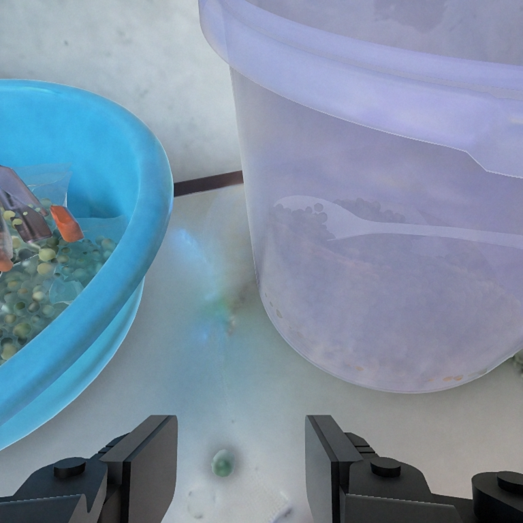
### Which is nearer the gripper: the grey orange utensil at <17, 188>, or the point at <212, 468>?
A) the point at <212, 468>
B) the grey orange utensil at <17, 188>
A) the point at <212, 468>

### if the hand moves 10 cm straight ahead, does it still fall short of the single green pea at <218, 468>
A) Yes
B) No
B) No

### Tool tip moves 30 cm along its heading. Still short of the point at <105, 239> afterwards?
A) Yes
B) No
B) No

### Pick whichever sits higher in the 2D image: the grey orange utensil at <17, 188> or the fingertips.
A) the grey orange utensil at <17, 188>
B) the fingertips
A) the grey orange utensil at <17, 188>

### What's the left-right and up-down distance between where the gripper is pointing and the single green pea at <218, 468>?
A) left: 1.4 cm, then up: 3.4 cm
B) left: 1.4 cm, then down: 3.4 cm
B) left: 1.4 cm, then down: 3.4 cm

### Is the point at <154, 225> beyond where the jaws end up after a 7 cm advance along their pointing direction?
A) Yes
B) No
B) No

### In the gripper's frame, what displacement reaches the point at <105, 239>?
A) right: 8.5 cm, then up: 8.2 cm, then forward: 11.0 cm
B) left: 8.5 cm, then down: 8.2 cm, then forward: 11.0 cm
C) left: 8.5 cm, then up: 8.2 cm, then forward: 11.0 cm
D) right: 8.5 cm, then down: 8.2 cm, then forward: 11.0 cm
C) left: 8.5 cm, then up: 8.2 cm, then forward: 11.0 cm

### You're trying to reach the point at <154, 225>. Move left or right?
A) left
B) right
A) left

